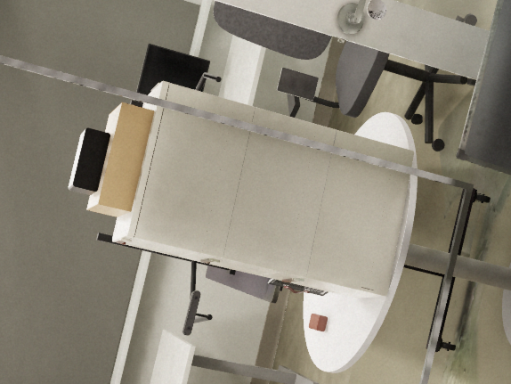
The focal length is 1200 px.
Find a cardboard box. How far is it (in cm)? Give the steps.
Pixel: (123, 121)
Endpoints: (107, 214), (133, 105)
Size in the image = √((133 - 107)² + (214 - 105)²) = 112 px
Real size ≈ 34.7 cm
Distance = focal length × real size / size in the image = 1200 × 34.7 / 112 = 371.8 cm
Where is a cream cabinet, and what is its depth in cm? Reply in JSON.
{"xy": [344, 265], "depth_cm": 366.2}
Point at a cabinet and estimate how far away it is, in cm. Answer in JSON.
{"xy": [286, 171], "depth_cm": 362.1}
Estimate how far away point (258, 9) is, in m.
3.777
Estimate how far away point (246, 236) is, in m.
3.558
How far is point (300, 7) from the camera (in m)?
3.819
